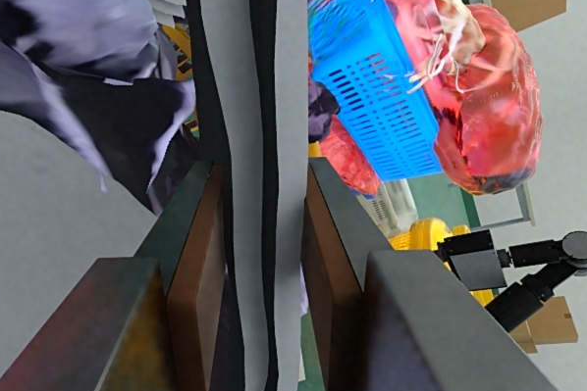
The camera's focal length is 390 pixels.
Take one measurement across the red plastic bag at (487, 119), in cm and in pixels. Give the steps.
Real span ≈ 39.0 cm
Edge pixels: (487, 5), (487, 193)
Apparent span = 193 − 5 = 188 px
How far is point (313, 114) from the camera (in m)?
0.61
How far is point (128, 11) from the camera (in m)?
0.24
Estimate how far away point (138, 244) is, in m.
0.20
